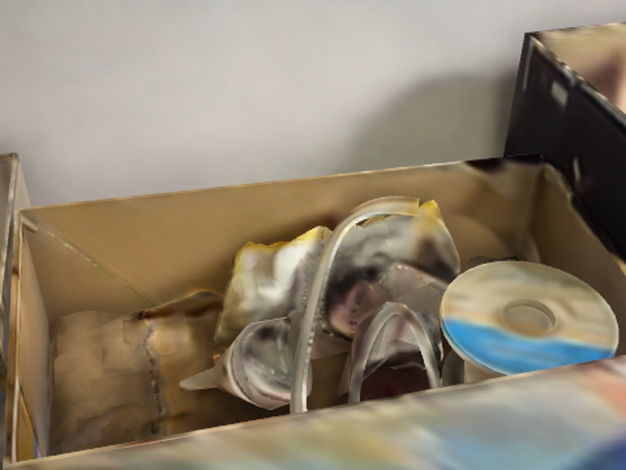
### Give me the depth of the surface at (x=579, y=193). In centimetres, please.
26.5 cm.

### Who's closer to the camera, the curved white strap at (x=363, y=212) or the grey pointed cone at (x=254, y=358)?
The grey pointed cone.

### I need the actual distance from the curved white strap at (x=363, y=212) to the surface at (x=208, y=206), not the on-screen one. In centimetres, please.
5.1 cm.

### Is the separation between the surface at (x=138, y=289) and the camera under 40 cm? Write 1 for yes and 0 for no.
1

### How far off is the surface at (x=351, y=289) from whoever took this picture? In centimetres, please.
25.3 cm.

